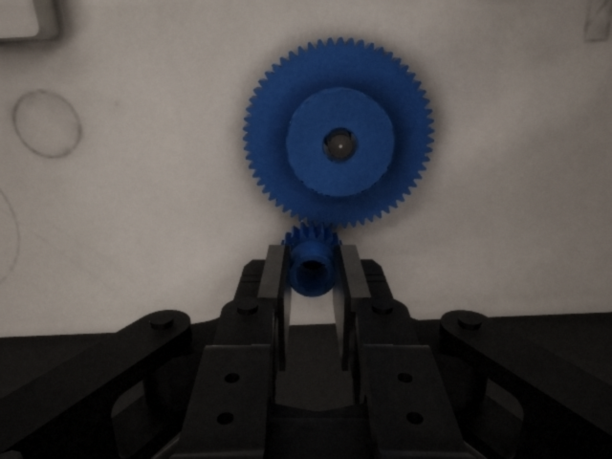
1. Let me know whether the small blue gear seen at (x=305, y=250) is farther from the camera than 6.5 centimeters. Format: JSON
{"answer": true}
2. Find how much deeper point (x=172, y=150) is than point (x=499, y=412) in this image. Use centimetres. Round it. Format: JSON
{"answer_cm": 6}
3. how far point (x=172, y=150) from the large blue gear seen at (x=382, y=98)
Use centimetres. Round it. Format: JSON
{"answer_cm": 7}
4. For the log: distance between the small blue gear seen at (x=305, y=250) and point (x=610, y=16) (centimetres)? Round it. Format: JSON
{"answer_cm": 12}
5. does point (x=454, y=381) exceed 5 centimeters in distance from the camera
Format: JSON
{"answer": true}
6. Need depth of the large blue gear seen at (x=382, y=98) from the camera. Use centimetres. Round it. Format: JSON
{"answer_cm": 15}
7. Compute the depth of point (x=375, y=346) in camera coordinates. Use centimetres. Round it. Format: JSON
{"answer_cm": 8}
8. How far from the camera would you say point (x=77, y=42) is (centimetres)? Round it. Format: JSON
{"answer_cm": 15}
